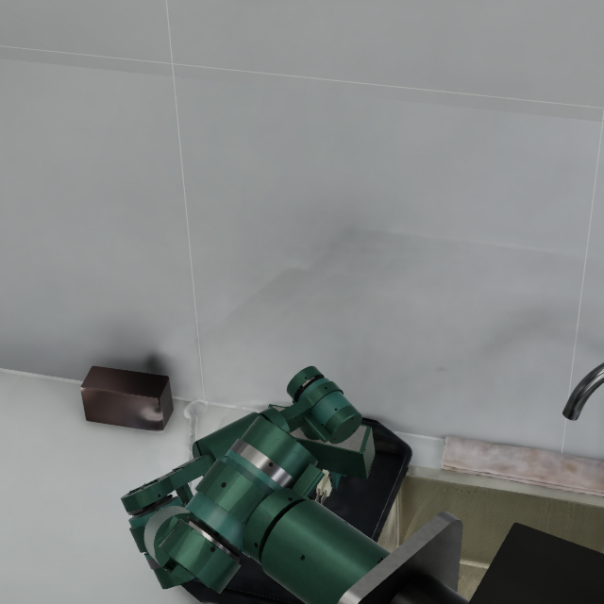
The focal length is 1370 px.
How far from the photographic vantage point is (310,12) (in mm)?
1833

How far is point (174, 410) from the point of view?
2.316 meters

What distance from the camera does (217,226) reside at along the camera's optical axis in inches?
82.38

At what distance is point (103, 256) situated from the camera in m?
2.189

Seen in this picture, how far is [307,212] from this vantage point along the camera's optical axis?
6.674ft

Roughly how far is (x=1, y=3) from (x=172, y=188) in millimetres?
363

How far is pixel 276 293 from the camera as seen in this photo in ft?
7.034

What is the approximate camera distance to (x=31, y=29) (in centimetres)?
196.2

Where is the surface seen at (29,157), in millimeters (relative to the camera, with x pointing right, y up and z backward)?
(-417, 222, -2104)

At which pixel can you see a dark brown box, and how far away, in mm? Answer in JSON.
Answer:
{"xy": [115, 397], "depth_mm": 2245}

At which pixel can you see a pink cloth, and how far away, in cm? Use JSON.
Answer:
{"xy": [532, 463], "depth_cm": 218.2}

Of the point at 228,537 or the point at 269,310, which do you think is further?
the point at 269,310

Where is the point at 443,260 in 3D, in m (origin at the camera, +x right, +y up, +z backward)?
(0.208, 0.062, -2.023)

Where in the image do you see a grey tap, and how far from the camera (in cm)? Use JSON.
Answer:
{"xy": [570, 411], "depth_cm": 188.5}

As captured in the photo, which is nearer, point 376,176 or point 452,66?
point 452,66

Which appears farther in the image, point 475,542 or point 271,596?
point 475,542

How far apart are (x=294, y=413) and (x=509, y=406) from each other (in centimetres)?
53.7

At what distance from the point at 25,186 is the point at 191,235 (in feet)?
0.897

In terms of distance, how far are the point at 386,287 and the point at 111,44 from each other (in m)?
0.541

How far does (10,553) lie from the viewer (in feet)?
6.800

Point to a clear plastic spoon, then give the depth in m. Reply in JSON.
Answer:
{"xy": [193, 408], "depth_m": 2.307}
